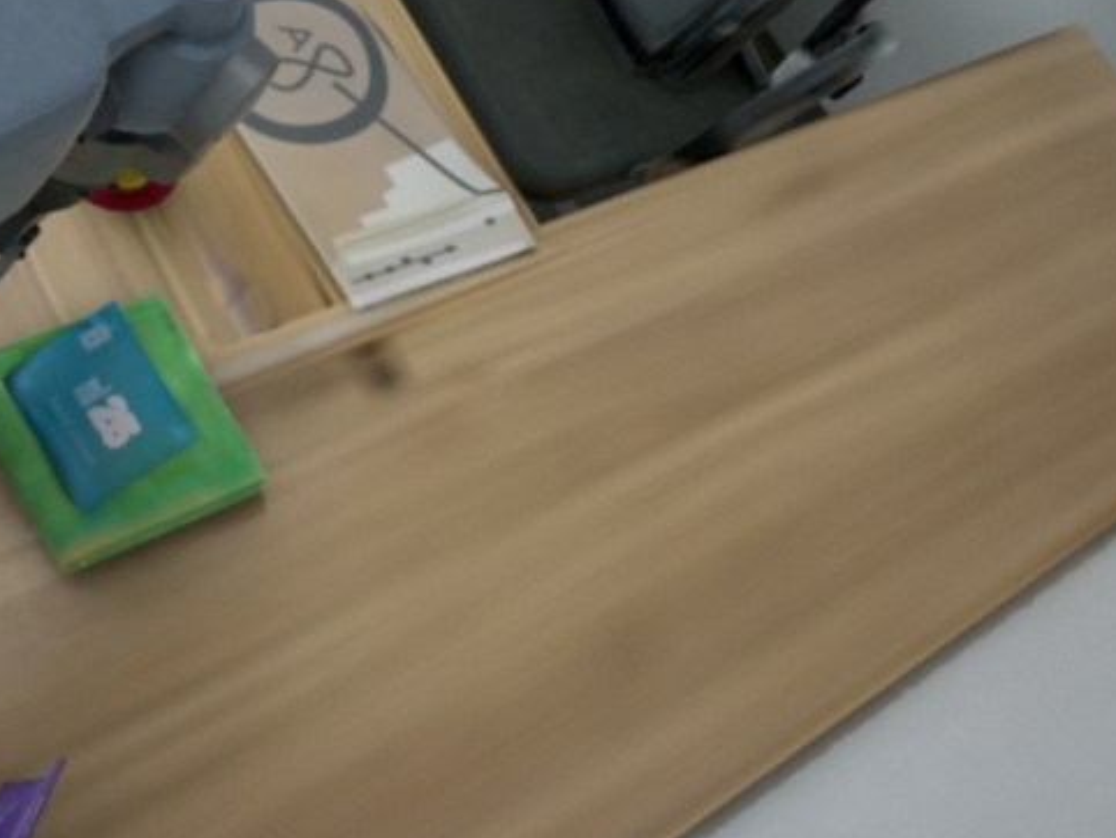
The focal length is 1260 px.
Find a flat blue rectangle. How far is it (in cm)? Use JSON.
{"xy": [128, 415], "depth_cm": 84.3}
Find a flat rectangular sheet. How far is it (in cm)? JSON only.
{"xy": [376, 137], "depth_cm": 104.0}
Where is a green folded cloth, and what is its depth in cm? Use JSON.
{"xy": [114, 524], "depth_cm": 81.6}
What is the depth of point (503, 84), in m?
1.557
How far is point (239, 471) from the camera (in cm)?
85.5
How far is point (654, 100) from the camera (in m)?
1.630
